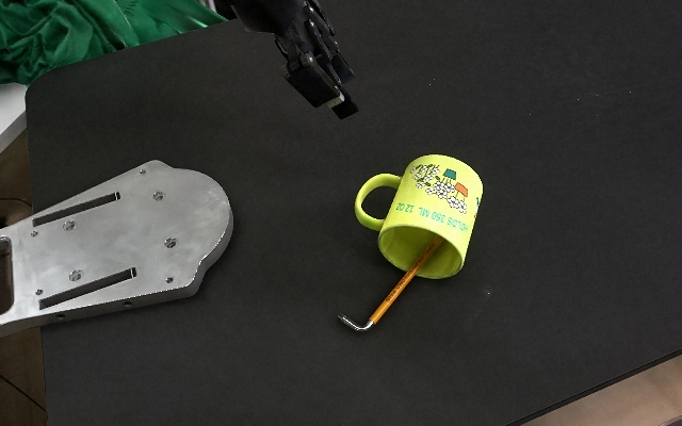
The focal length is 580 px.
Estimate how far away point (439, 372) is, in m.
0.536
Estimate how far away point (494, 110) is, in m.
0.742
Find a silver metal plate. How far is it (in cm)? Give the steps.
Pixel: (115, 226)
Edges: (9, 263), (233, 215)
Apparent size = sqrt((233 - 9)^2 + (263 - 215)^2) = 229 px
Physical size ≈ 23.9 cm
Distance from the camera = focal length * physical size / apparent size = 580 * 23.9 / 229 = 60.5 cm
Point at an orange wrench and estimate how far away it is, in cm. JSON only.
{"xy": [392, 297], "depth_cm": 57.6}
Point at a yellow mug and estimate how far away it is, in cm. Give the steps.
Pixel: (420, 217)
Edges: (357, 196), (472, 227)
Apparent size = sqrt((472 - 357)^2 + (227 - 196)^2) = 119 px
Physical size ≈ 12.0 cm
Distance from the camera = focal length * physical size / apparent size = 580 * 12.0 / 119 = 58.5 cm
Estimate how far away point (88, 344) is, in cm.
57.5
